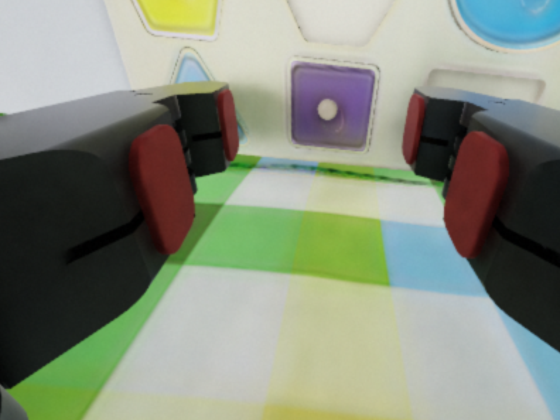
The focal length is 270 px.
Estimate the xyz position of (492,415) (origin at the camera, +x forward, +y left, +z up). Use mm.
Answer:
(87, -76, -72)

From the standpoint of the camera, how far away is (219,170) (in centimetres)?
14.0

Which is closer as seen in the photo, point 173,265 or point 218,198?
point 173,265

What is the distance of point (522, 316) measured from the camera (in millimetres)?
55

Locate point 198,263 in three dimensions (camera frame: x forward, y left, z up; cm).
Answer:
(14.3, 3.6, -2.5)

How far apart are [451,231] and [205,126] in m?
0.110

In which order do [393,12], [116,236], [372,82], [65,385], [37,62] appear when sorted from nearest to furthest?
[116,236]
[65,385]
[393,12]
[372,82]
[37,62]

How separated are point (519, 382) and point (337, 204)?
0.127m

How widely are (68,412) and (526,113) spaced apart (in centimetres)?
16.8

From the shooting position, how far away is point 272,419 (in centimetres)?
9.1

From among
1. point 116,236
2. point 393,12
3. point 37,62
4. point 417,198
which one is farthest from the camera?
point 37,62

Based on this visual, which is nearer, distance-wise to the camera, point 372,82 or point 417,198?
point 372,82

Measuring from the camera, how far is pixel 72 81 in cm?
21.8

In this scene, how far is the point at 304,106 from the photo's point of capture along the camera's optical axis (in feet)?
0.592

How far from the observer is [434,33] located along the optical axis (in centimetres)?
13.7

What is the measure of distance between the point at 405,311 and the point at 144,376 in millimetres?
103

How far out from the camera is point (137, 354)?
0.110 meters

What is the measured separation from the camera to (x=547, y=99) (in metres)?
0.140

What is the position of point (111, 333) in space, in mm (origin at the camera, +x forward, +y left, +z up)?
(119, 61, -46)

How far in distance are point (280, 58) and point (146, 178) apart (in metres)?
0.136

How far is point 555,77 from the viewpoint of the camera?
0.436 feet

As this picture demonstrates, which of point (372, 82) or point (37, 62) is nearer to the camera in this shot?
point (372, 82)

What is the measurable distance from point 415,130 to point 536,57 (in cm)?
10.5
